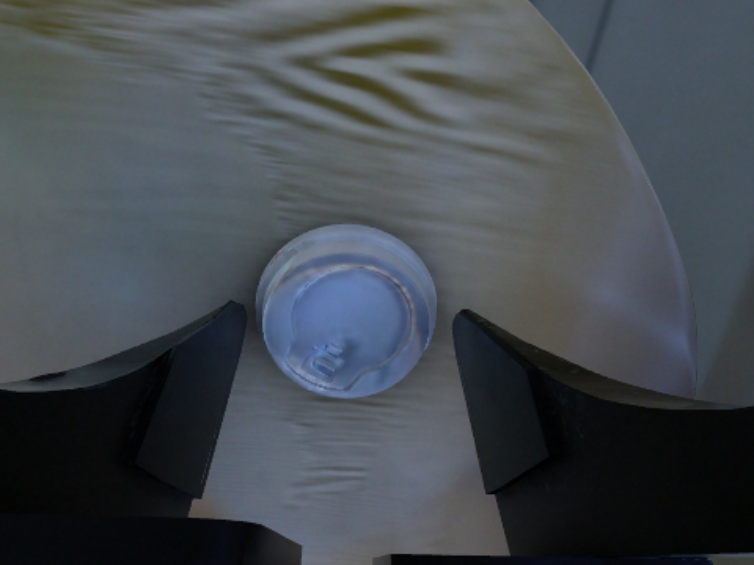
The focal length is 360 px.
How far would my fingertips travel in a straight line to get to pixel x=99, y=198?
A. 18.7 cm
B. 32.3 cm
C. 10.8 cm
C.

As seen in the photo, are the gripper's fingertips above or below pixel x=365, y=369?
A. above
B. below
A.

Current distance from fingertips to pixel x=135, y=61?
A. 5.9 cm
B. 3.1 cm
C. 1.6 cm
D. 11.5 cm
D.

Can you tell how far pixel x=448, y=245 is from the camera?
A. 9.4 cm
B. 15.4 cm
B.

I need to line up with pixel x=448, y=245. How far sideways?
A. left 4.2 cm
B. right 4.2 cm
B.

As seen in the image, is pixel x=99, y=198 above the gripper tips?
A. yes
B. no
A.

